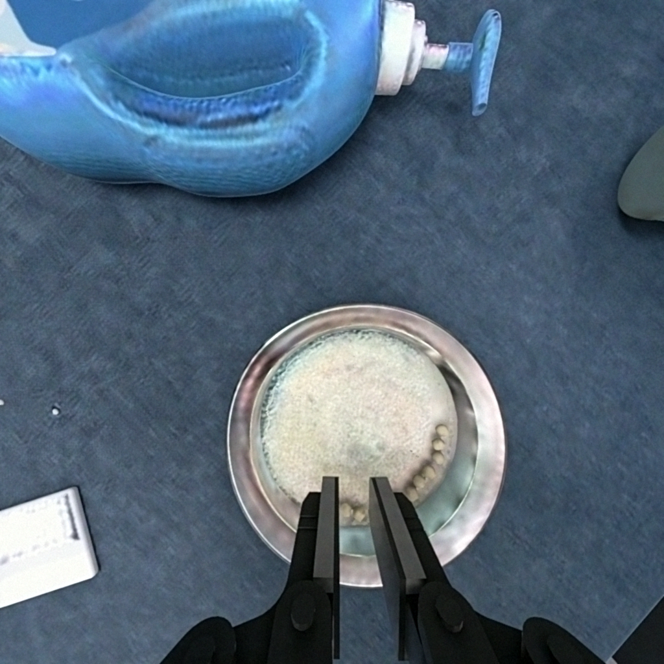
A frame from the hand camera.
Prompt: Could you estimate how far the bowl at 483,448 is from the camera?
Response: It's roughly 10.6 centimeters from the lens.

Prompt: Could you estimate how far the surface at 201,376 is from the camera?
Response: It's roughly 14.8 centimeters from the lens.

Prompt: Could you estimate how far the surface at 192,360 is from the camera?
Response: It's roughly 14.9 centimeters from the lens.

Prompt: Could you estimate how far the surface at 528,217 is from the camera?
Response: It's roughly 15.2 centimeters from the lens.

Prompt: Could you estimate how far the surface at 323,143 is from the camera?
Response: It's roughly 11.9 centimeters from the lens.

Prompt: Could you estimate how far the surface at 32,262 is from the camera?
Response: It's roughly 15.2 centimeters from the lens.

